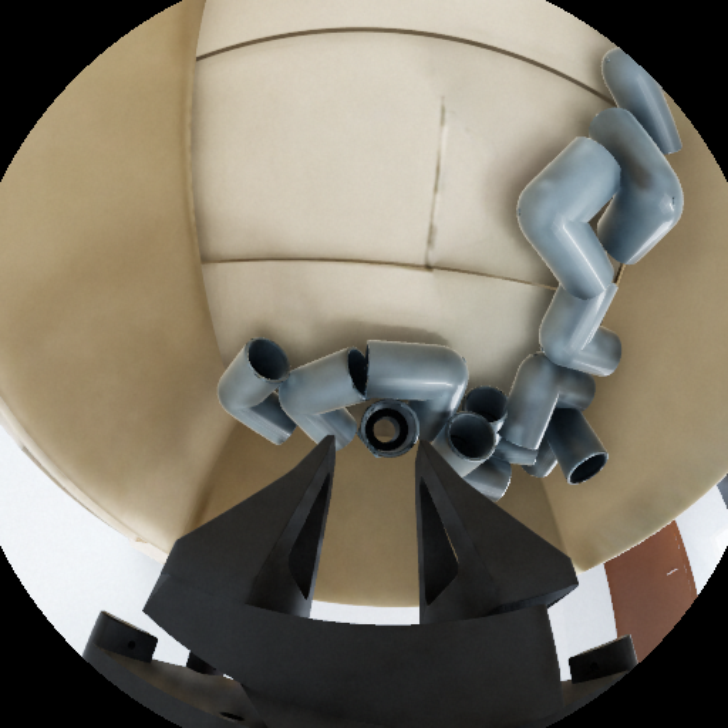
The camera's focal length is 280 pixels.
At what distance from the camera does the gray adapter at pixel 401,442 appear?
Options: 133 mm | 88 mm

133 mm

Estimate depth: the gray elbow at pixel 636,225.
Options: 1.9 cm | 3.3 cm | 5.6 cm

5.6 cm

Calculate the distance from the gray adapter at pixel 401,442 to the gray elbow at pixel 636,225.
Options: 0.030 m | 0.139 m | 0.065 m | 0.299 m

0.139 m

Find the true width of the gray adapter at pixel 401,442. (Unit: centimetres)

2.6 cm

